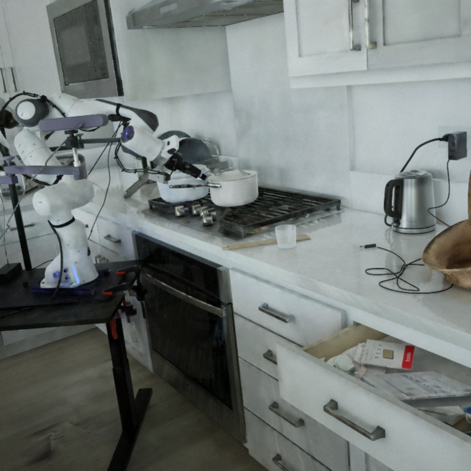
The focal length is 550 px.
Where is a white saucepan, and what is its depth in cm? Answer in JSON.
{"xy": [225, 197], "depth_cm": 219.5}
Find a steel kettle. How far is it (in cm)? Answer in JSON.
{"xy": [406, 213], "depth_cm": 178.9}
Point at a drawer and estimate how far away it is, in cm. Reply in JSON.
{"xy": [287, 453], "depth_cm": 185.2}
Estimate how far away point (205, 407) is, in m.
2.295
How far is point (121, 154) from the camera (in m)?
3.989
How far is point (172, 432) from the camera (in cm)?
246.3
